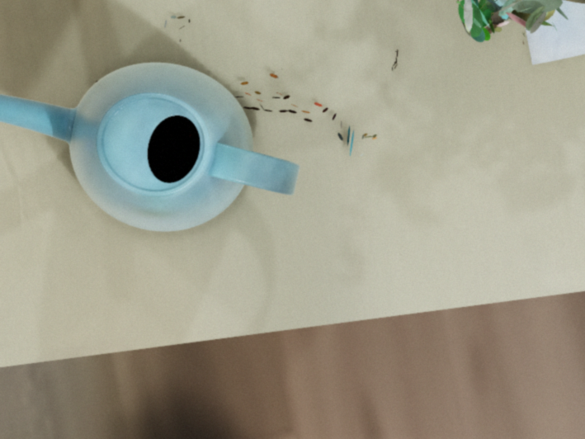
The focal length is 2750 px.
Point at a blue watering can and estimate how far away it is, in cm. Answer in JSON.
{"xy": [169, 106], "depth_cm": 209.8}
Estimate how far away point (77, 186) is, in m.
2.257
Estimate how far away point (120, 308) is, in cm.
225.3
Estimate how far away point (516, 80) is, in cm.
227.7
